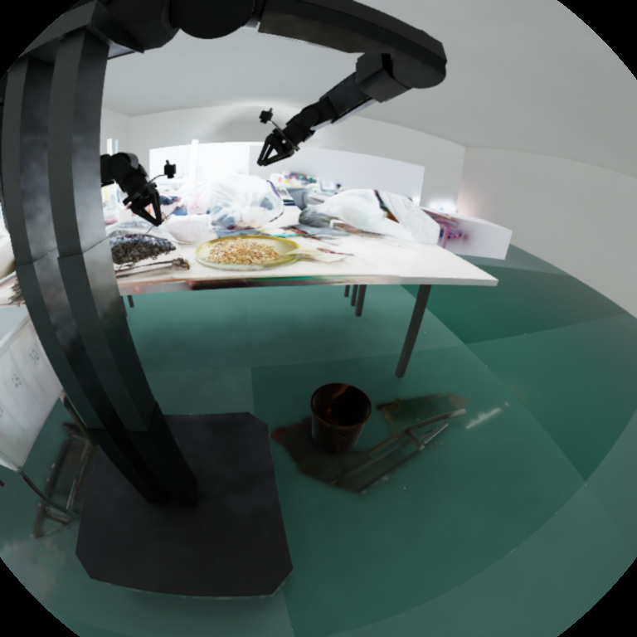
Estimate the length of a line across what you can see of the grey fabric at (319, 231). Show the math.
Physical size ≈ 24.9 cm
Edge pixels: (293, 228), (350, 235)
Size in pixels = √((350 − 293)² + (235 − 228)²) = 57 px
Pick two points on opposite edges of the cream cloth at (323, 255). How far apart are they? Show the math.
Physical size ≈ 14.5 cm
Edge pixels: (294, 250), (341, 259)
Size in pixels = √((341 − 294)² + (259 − 250)²) = 48 px
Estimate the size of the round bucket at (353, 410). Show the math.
Physical size ≈ 21.7 cm
Edge pixels: (311, 418), (369, 418)
Size in pixels = 369 − 311 = 58 px
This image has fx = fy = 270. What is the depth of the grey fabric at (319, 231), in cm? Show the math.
Depth = focal length × physical size / size in pixels = 270 × 24.9 / 57 = 117.9 cm
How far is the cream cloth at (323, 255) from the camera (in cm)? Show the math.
Depth = focal length × physical size / size in pixels = 270 × 14.5 / 48 = 81.6 cm
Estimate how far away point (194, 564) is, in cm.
42.4
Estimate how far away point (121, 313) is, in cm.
34.7
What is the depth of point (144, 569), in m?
0.370
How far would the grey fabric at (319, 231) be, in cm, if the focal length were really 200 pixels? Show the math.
Depth = focal length × physical size / size in pixels = 200 × 24.9 / 57 = 87.4 cm
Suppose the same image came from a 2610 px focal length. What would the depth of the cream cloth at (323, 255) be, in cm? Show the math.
Depth = focal length × physical size / size in pixels = 2610 × 14.5 / 48 = 788.4 cm
